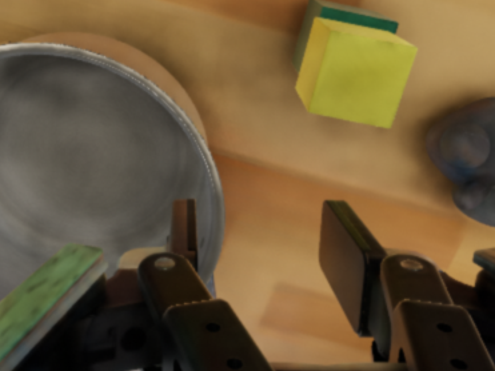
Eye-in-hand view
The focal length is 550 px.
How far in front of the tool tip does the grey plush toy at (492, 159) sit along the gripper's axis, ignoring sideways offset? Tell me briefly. Roughly 0.049 metres.
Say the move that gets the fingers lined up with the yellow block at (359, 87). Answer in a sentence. The offset is 0.037 metres right and 0.038 metres up.
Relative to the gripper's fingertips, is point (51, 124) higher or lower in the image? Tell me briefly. Point (51, 124) is higher in the image.
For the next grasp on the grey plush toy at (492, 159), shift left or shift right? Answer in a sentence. For the grey plush toy at (492, 159), it's right.
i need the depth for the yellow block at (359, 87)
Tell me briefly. About 0.183 metres.
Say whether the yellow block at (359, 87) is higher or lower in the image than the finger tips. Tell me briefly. The yellow block at (359, 87) is higher in the image.
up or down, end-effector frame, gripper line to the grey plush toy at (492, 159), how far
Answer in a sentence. Move 0.003 metres up.
